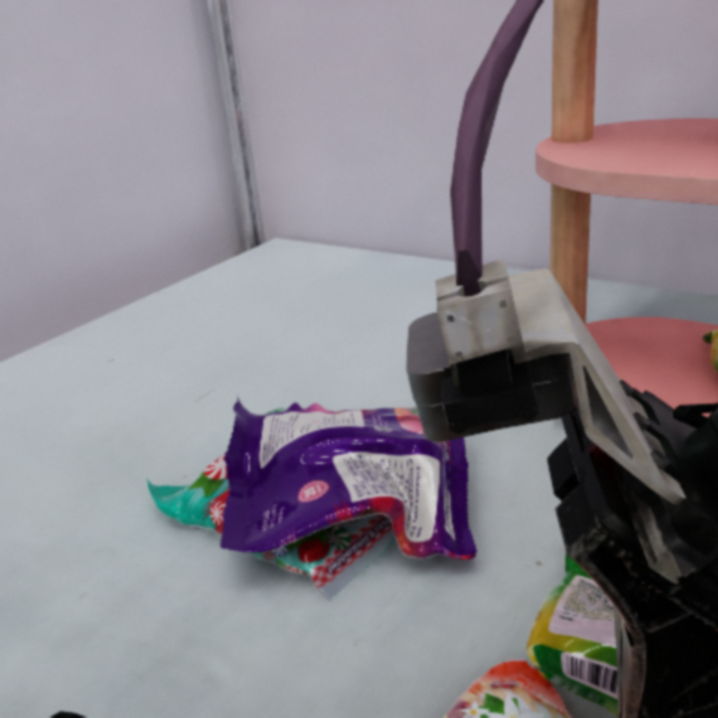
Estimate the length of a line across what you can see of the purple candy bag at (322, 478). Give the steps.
True size ≈ 15.1 cm
Edge pixels: (227, 473), (467, 486)
Size in pixels = √((467 - 227)² + (486 - 473)²) = 240 px
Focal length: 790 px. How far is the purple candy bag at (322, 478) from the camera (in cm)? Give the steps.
Distance = focal length · true size / size in pixels = 790 · 15.1 / 240 = 49.7 cm
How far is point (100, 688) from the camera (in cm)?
40.0
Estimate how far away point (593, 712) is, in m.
0.363
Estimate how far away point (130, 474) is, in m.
0.579
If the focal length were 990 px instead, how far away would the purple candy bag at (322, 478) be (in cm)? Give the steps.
Distance = focal length · true size / size in pixels = 990 · 15.1 / 240 = 62.3 cm
